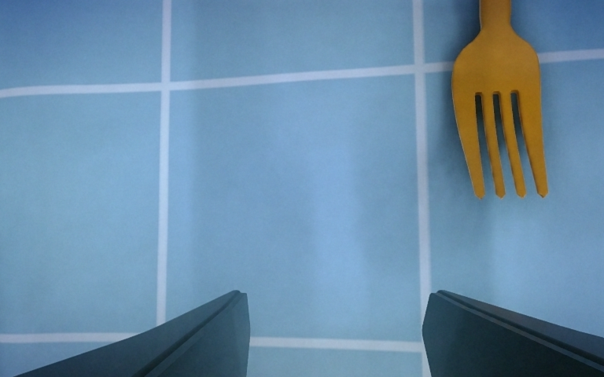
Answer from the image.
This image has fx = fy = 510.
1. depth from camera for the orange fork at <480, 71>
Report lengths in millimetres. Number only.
144
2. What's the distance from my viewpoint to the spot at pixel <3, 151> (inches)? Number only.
6.9
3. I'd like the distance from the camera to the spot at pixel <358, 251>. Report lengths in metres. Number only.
0.153
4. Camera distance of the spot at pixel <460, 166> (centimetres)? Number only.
14.8
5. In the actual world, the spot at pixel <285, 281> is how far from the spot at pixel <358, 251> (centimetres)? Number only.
2.4
